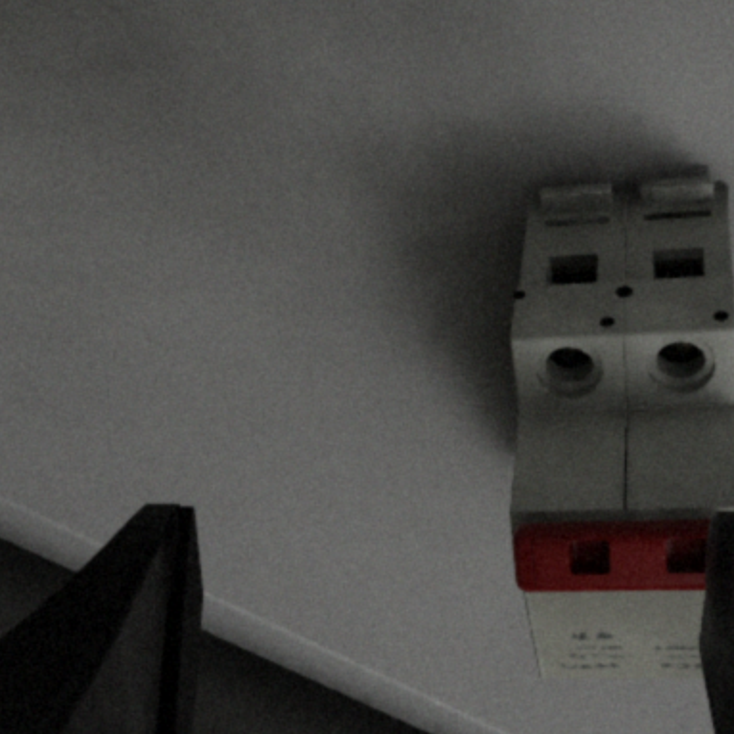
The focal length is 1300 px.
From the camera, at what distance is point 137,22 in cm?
21.5

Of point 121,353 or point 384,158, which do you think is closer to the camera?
point 384,158

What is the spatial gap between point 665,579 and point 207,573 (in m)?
0.159

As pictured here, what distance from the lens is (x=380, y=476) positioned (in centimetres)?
28.1

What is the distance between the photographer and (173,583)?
146 millimetres

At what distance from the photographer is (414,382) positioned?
0.260 m

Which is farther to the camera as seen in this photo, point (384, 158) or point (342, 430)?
point (342, 430)

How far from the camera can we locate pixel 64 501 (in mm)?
305

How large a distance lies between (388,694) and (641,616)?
156mm

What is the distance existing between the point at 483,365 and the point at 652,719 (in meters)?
0.130

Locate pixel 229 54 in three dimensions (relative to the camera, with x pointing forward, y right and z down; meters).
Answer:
(0.216, -0.022, -0.051)

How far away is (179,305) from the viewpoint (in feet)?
0.841

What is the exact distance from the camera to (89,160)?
0.773 ft

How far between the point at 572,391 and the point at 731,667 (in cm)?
6.7

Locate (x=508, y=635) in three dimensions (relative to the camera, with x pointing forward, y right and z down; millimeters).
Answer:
(314, 35, 66)

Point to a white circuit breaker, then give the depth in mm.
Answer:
[612, 372], 195 mm

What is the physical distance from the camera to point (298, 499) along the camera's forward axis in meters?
0.291
